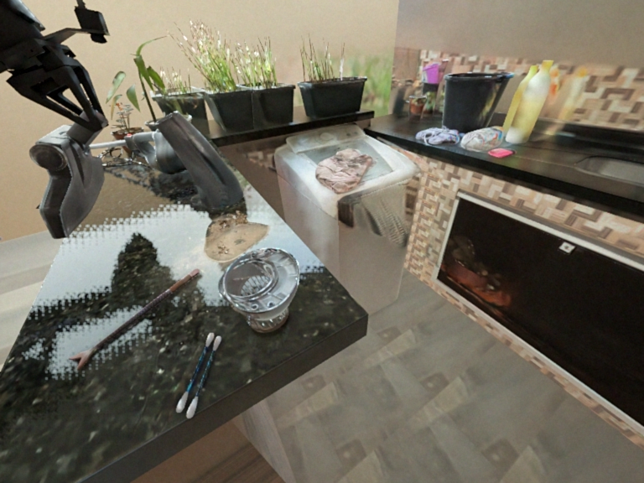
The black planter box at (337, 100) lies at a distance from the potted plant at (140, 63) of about 81.5 cm.
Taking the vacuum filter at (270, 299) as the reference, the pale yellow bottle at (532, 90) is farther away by 76.2 cm.
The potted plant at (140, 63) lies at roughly 74.3 cm from the camera.
